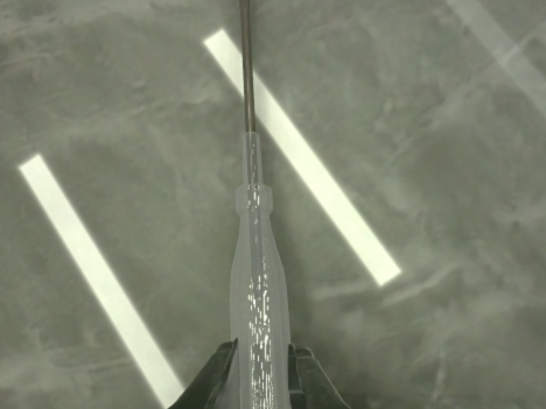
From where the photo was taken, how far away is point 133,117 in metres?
0.166

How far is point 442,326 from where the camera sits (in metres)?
0.150

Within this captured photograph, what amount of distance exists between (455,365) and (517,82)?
81mm

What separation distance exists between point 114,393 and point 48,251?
0.044 m

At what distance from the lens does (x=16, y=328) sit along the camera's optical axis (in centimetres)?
15.9

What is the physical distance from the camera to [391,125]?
0.160 m

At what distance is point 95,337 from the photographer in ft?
0.514

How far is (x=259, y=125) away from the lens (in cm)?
16.3

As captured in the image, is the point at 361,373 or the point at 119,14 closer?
the point at 361,373

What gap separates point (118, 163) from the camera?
0.164 metres

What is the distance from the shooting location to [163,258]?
0.521 ft

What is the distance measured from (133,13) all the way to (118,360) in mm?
103

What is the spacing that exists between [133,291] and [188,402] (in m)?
0.064

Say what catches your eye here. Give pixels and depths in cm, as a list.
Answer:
- small screwdriver (257, 293): 13.5 cm

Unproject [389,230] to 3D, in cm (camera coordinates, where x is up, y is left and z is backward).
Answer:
(-0.7, -3.2, -15.5)

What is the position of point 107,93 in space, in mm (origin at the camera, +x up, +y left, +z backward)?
(33, 50, -168)
